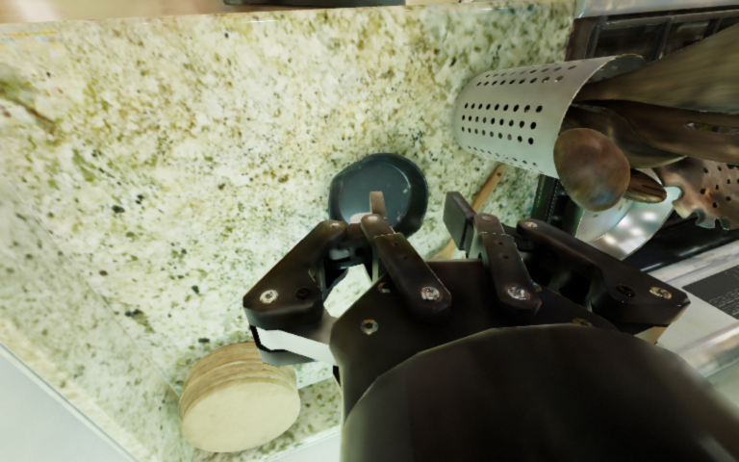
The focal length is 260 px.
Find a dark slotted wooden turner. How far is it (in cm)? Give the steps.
Location: (691, 141)
Opposite edges: (653, 146), (658, 104)
Apparent span = sqrt((658 - 653)^2 + (146 - 104)^2) = 42 px
Real span: about 3.8 cm
Distance = focal length * real span / apparent span = 260 * 3.8 / 42 = 23.5 cm
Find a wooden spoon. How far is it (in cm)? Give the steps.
Location: (591, 189)
Opposite edges: (558, 136), (621, 199)
Apparent span = sqrt((621 - 558)^2 + (199 - 136)^2) = 89 px
Real span: about 7.3 cm
Distance = focal length * real span / apparent span = 260 * 7.3 / 89 = 21.3 cm
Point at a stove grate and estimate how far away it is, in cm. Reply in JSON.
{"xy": [653, 54], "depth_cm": 43.4}
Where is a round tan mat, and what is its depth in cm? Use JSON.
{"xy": [243, 373], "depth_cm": 40.9}
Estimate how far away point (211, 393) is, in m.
0.389
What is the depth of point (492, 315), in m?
0.077
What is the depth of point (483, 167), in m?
0.456
